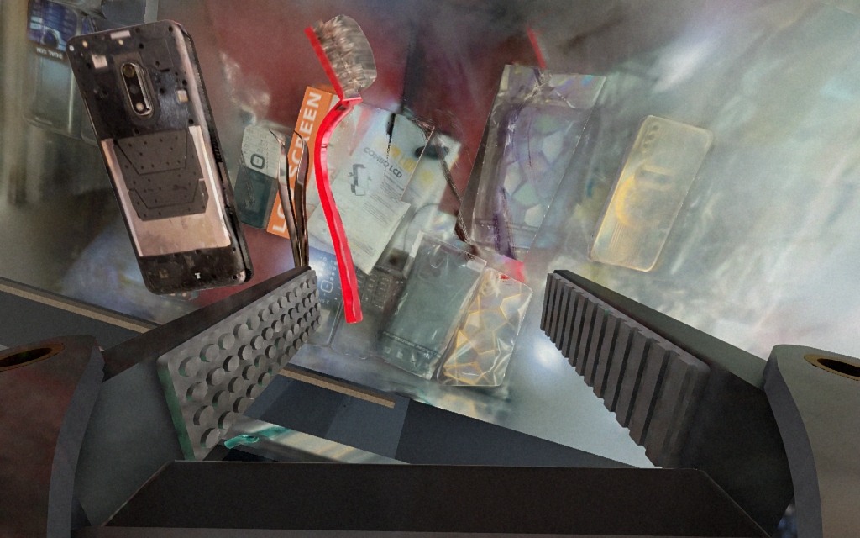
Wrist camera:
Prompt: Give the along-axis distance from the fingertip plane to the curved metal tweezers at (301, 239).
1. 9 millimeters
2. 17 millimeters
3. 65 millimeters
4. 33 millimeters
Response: 3

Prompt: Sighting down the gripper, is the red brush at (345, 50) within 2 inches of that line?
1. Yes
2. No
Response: 2

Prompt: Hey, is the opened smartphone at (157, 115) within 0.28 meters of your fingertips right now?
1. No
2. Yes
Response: 2

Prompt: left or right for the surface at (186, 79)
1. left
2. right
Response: 1

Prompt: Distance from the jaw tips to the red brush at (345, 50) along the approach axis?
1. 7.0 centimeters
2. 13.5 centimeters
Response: 1

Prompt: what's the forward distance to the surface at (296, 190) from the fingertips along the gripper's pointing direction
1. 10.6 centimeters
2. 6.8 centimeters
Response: 2

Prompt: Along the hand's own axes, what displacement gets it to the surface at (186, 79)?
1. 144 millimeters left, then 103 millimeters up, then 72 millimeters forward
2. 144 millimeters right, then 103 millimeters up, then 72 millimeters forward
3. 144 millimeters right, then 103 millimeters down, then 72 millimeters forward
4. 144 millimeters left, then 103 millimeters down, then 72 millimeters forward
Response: 1

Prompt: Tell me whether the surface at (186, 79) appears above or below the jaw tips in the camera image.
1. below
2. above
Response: 2

